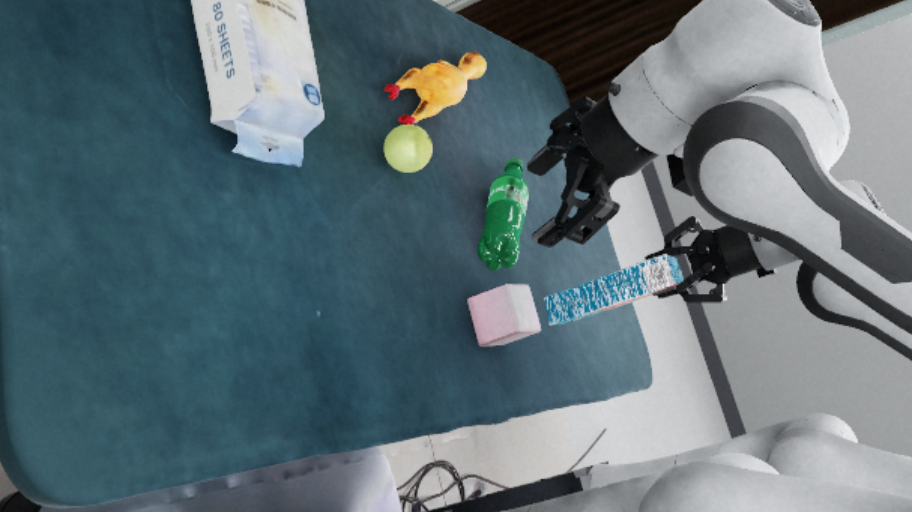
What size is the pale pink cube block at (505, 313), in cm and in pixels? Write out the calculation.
True size ~ 9.5 cm
Edge pixels: (473, 325), (534, 304)
Size in pixels = sqrt((534 - 473)**2 + (325 - 304)**2) = 65 px
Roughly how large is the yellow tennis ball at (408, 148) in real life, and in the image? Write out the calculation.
True size ~ 6.5 cm
Edge pixels: (408, 124), (408, 172)
Size in pixels = 172 - 124 = 48 px
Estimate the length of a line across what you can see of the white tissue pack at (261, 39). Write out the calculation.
True size ~ 12.6 cm
Edge pixels: (201, 52), (309, 30)
Size in pixels = sqrt((309 - 201)**2 + (52 - 30)**2) = 110 px
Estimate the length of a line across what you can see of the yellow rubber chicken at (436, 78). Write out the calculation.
True size ~ 7.1 cm
Edge pixels: (430, 64), (448, 106)
Size in pixels = sqrt((448 - 430)**2 + (106 - 64)**2) = 46 px
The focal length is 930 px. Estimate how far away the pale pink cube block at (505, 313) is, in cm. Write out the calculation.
Depth = focal length * true size / size in pixels = 930 * 9.5 / 65 = 135.9 cm
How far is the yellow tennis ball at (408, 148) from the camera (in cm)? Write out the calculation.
Depth = focal length * true size / size in pixels = 930 * 6.5 / 48 = 125.9 cm
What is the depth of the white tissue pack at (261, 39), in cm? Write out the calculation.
Depth = focal length * true size / size in pixels = 930 * 12.6 / 110 = 106.5 cm
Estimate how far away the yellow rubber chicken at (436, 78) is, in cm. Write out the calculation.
Depth = focal length * true size / size in pixels = 930 * 7.1 / 46 = 143.5 cm
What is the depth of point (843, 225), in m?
0.677
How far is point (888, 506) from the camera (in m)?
0.809
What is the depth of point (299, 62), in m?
1.037
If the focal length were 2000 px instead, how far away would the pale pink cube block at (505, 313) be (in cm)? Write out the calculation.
Depth = focal length * true size / size in pixels = 2000 * 9.5 / 65 = 292.3 cm
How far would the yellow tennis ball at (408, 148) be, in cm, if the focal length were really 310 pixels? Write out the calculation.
Depth = focal length * true size / size in pixels = 310 * 6.5 / 48 = 42.0 cm
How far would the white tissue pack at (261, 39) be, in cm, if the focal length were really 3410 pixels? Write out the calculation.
Depth = focal length * true size / size in pixels = 3410 * 12.6 / 110 = 390.6 cm
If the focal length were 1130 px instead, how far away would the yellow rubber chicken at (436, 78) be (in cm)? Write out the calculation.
Depth = focal length * true size / size in pixels = 1130 * 7.1 / 46 = 174.4 cm
